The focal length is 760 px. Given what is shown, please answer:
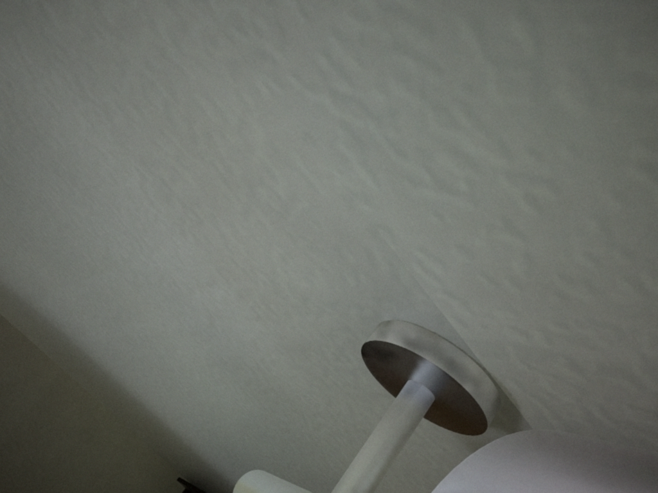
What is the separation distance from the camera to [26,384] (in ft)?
3.25

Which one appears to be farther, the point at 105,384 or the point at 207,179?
the point at 105,384

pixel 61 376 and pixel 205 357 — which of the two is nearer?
pixel 205 357

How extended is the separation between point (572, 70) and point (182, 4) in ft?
0.34

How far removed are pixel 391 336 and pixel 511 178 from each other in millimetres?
97

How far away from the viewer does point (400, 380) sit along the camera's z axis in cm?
26.5

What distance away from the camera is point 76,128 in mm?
304

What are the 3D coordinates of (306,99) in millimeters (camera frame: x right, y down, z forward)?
(-6, -37, 190)

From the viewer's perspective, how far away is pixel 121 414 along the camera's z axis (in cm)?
99.4

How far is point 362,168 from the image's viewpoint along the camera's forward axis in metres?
0.20

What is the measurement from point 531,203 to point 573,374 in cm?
6.7

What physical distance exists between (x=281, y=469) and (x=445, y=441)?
303mm

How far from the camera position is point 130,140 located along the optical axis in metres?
0.28

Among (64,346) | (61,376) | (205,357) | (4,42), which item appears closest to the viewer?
(4,42)

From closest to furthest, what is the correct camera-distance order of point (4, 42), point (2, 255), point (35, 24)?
point (35, 24) < point (4, 42) < point (2, 255)

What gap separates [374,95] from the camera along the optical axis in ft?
0.56

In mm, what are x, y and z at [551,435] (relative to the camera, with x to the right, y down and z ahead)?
(51, 44, 176)

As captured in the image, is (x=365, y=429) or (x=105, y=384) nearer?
(x=365, y=429)

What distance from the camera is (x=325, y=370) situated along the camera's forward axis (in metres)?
0.34

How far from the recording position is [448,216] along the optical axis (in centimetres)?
19.0

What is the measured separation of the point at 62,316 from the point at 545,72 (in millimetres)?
620

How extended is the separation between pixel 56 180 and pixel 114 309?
0.16 metres

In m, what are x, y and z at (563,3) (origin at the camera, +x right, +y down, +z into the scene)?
(0.038, -0.040, 0.124)
